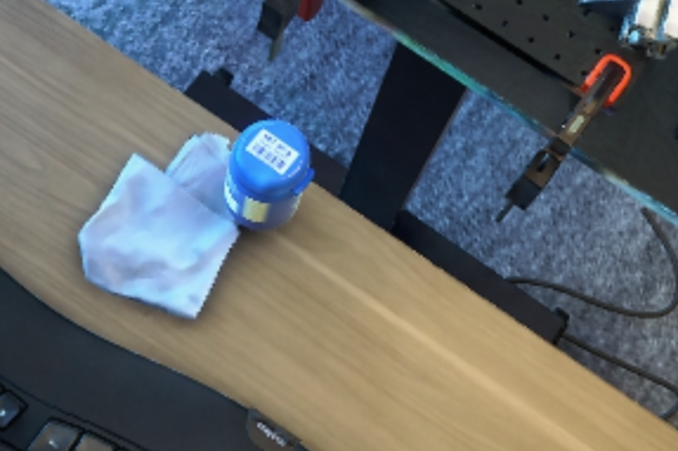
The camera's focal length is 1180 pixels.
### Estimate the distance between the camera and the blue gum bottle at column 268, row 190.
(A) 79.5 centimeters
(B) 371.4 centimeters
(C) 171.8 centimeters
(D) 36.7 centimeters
A

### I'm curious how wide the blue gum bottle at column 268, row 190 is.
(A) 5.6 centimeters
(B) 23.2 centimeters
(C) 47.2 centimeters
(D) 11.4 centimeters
A

